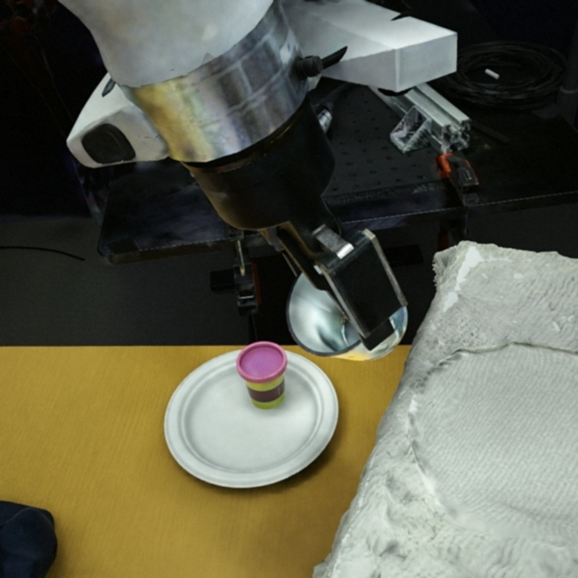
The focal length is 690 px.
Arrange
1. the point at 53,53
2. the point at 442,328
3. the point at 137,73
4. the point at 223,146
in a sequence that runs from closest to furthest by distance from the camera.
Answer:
the point at 137,73, the point at 223,146, the point at 442,328, the point at 53,53

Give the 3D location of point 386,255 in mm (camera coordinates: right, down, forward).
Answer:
(281, -97, 1989)

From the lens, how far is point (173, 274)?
2076 mm

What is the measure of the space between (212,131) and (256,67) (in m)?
0.035

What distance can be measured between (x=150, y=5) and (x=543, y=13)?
182.9cm

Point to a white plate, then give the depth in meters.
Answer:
(199, 434), 0.691 meters

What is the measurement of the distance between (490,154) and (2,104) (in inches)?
67.08

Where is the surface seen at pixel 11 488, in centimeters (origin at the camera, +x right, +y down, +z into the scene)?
(-26.8, 19.3, 66.8)

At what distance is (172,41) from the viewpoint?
0.289m

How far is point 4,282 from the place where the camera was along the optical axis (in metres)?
2.127

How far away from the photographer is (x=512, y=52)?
39.67 inches

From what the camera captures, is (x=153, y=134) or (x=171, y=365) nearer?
(x=153, y=134)

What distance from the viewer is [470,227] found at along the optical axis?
2106 millimetres

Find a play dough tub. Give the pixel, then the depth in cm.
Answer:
(266,393), 68.6 cm

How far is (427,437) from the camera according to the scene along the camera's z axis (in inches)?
18.65

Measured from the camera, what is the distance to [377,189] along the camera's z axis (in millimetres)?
805

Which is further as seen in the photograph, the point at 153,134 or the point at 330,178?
the point at 330,178

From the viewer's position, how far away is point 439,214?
788mm

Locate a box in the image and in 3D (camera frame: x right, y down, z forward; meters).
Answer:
[473,253], at (0.164, -0.032, 0.616)

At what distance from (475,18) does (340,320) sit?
33.87 inches
